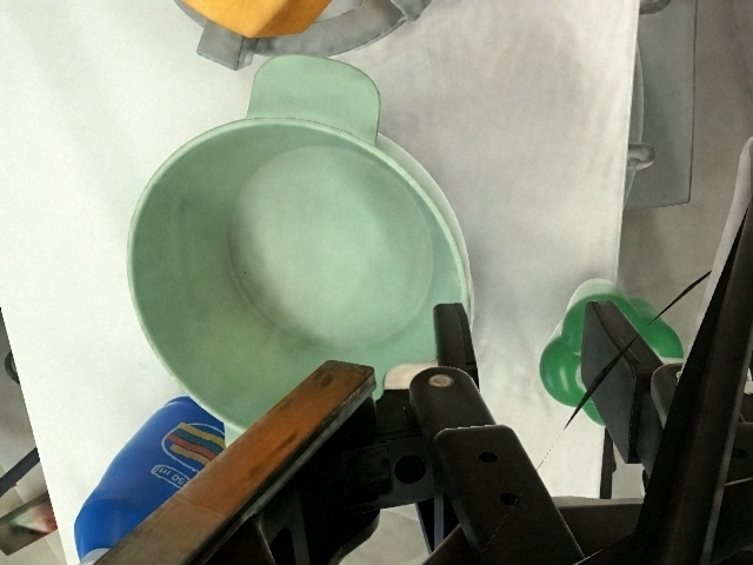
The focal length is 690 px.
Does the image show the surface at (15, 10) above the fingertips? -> Yep
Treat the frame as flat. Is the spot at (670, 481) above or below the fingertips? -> Below
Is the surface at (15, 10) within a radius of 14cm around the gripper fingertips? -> Nope
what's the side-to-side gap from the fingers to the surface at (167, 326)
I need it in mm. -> Left: 116mm
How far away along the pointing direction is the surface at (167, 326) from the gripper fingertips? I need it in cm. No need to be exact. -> 7cm
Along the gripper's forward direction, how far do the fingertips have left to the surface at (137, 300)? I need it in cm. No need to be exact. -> 6cm
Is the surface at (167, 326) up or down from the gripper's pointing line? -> Down
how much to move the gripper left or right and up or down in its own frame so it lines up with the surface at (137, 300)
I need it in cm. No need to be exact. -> Left: 12cm, down: 2cm
